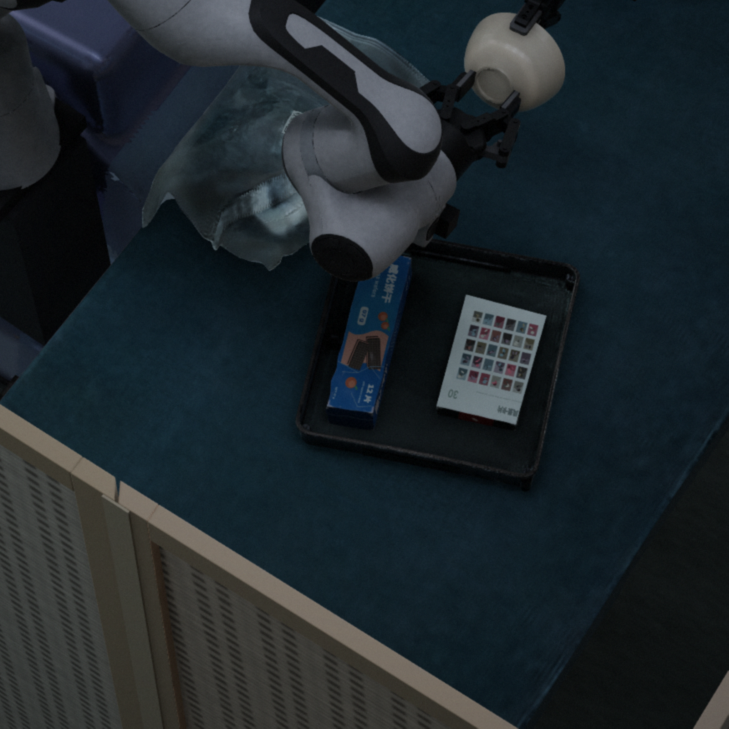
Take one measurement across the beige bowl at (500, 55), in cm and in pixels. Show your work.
Real size: about 11.6 cm
Opposite edges: (468, 41), (560, 88)
Size in pixels = sqrt((560 - 468)^2 + (88 - 41)^2) = 103 px
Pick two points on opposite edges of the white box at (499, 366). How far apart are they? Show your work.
Real size: about 9.5 cm
Opposite edges: (449, 353), (529, 375)
Size in pixels = sqrt((529 - 449)^2 + (375 - 353)^2) = 83 px
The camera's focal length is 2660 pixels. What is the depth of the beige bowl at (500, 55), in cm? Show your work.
Distance from the camera = focal length * real size / size in pixels = 2660 * 11.6 / 103 = 299.6 cm
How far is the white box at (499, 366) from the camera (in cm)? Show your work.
Distance from the camera = focal length * real size / size in pixels = 2660 * 9.5 / 83 = 304.5 cm
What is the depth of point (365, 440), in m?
3.040
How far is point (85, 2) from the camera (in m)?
3.315
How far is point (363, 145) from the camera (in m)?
2.674
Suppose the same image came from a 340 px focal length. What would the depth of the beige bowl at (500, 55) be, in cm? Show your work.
Distance from the camera = focal length * real size / size in pixels = 340 * 11.6 / 103 = 38.3 cm
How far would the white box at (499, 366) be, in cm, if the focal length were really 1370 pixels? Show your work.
Distance from the camera = focal length * real size / size in pixels = 1370 * 9.5 / 83 = 156.8 cm
